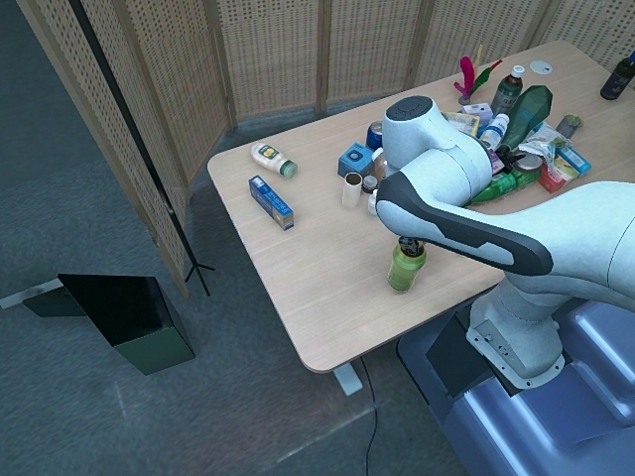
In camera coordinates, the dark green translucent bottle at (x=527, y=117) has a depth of 1.23 metres.
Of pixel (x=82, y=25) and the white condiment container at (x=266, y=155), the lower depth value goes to pixel (x=82, y=25).
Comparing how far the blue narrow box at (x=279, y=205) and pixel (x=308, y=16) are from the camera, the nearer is the blue narrow box at (x=279, y=205).
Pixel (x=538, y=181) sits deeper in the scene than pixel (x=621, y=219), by 0.82 metres.
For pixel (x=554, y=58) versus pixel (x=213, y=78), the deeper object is pixel (x=213, y=78).
